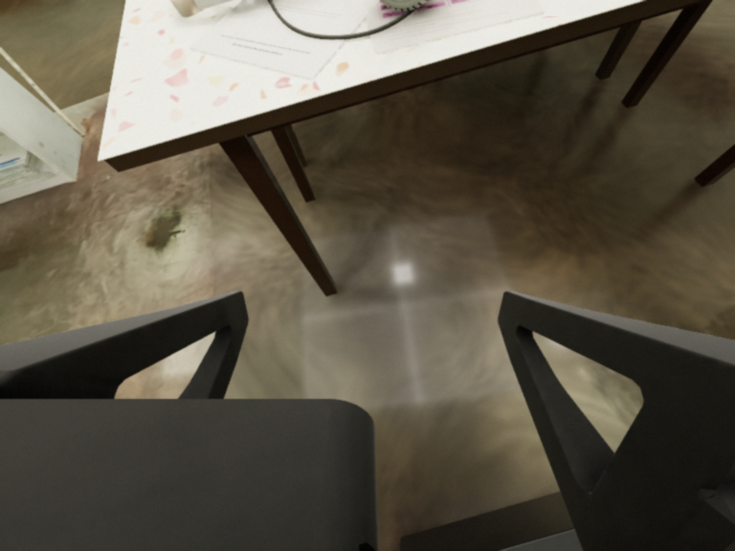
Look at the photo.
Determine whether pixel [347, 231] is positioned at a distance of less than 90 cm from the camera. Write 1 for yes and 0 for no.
0

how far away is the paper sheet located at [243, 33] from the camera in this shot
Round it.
Its depth is about 41 cm.

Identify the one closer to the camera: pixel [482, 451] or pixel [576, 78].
Pixel [482, 451] is closer.

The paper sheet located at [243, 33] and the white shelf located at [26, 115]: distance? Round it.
Roughly 157 cm.

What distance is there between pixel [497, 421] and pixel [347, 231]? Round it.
They're about 75 cm apart.

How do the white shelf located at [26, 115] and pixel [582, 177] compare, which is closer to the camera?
Looks like pixel [582, 177].

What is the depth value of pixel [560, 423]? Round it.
About 9 cm.

